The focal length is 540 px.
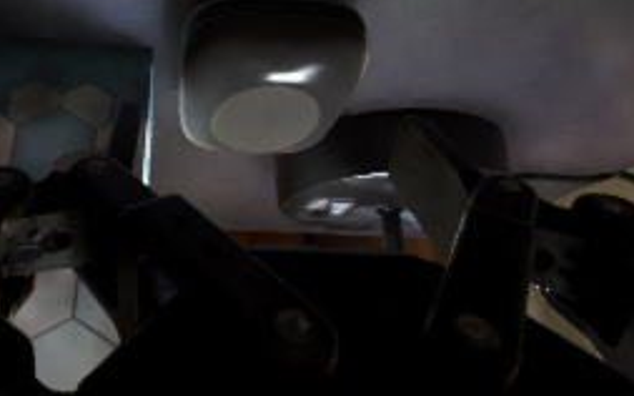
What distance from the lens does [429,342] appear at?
0.278 feet

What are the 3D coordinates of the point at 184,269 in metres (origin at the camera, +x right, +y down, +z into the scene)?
(-0.021, 0.011, 0.083)

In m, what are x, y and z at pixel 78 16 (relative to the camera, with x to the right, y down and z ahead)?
(-0.082, -0.063, 0.170)

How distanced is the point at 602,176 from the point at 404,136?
9.42 inches

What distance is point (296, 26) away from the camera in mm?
153

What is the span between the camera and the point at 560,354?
0.095m

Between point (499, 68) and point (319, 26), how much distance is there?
10.4 centimetres

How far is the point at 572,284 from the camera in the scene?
0.138 metres

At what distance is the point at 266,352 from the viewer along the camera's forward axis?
0.243 ft

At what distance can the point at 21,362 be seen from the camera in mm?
67

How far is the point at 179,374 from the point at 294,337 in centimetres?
1.6

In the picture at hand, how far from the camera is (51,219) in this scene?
0.103 m

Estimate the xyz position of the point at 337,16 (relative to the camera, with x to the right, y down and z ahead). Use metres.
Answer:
(0.005, -0.053, 0.158)

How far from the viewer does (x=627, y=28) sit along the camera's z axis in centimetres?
21.1

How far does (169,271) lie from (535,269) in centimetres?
8.6

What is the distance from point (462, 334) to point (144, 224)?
1.97 inches

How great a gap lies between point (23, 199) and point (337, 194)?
0.193 metres

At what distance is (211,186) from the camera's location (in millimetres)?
360
